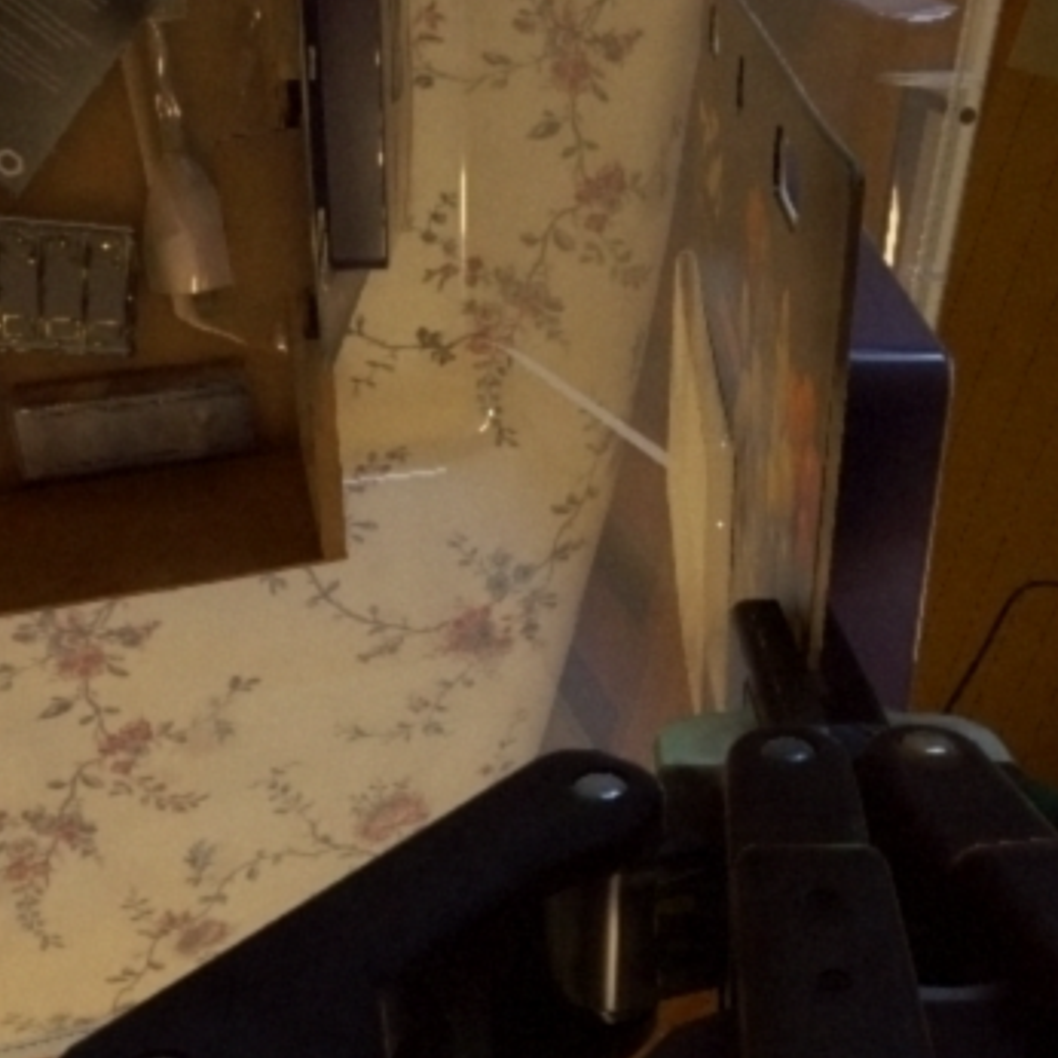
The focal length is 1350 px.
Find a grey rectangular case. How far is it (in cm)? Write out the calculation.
Pixel: (200, 408)
Endpoints: (12, 436), (250, 407)
Span in pixels = √((250 - 12)² + (436 - 407)²) = 240 px
True span ≈ 9.3 cm
Depth = focal length · true span / span in pixels = 1350 · 9.3 / 240 = 52.3 cm
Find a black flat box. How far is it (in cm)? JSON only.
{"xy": [350, 35], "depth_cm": 42.3}
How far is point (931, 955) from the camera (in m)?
0.129
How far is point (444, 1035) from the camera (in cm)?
10.7
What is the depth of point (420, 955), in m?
0.100
